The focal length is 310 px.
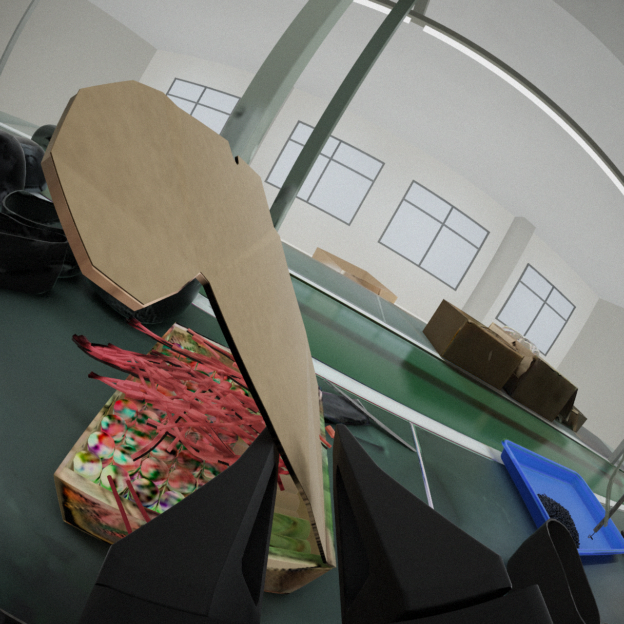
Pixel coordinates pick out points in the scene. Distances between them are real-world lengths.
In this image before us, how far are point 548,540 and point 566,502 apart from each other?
1.198 ft

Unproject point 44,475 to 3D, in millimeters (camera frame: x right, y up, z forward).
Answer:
(-153, -94, 113)

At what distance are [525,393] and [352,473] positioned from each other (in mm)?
1111

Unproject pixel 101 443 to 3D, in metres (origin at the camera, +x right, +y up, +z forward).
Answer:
(-0.098, -0.062, 0.113)

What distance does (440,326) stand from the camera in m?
0.936

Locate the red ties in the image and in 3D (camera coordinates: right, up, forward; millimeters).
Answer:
[228, 457], at (-38, -67, 129)

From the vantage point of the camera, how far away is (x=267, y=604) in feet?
0.390

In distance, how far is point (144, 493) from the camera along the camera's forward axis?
0.346 feet

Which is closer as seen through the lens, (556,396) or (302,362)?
(302,362)

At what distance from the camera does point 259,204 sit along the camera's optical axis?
6.60 inches

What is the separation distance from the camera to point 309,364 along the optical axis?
0.222m

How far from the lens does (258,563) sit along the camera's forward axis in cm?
6.9

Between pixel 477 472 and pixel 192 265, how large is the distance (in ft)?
1.510

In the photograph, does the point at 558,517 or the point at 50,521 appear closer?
the point at 50,521

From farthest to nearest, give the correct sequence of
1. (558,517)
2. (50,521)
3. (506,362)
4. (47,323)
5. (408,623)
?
1. (506,362)
2. (558,517)
3. (47,323)
4. (50,521)
5. (408,623)

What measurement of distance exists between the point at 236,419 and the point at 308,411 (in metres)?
0.039

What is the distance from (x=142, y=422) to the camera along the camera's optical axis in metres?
0.139

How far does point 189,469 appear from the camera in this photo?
0.132 metres
